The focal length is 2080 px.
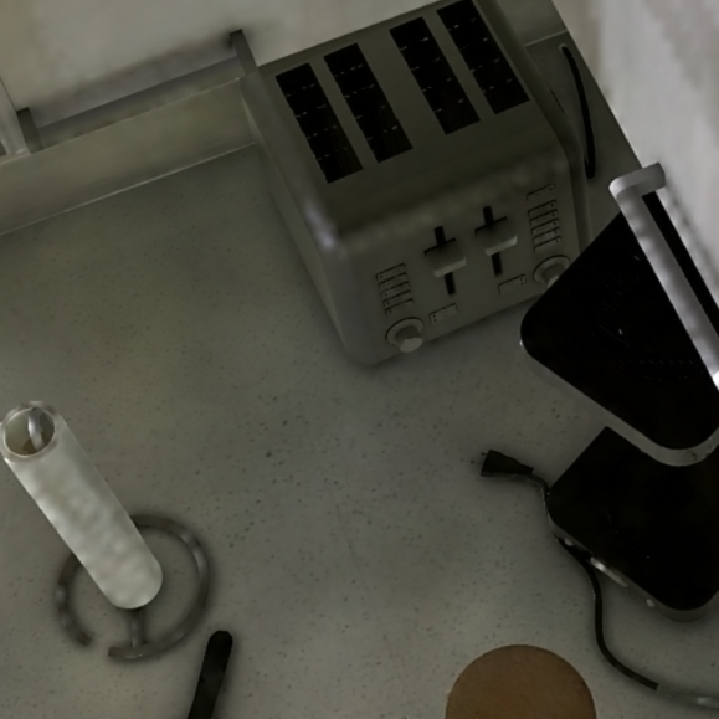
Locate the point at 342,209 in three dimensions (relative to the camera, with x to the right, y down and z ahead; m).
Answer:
(-0.015, -0.131, 1.820)

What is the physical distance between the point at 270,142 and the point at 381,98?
111 millimetres

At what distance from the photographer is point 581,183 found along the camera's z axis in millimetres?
1860

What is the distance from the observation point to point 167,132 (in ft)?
6.767

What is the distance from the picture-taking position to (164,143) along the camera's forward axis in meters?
2.075

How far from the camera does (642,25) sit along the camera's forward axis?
1.292m

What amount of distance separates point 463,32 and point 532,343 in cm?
49.5

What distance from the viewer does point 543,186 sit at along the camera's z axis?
1838 mm

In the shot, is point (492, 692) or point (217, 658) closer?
point (492, 692)

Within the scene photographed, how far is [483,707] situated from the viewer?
1.537 metres

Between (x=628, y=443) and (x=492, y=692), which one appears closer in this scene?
(x=492, y=692)

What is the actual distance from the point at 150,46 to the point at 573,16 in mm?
302

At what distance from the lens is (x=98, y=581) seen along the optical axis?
1.824 meters

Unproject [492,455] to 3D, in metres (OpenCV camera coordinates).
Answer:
(0.120, 0.086, 1.881)

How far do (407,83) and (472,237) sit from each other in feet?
0.504

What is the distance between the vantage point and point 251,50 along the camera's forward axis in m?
1.522
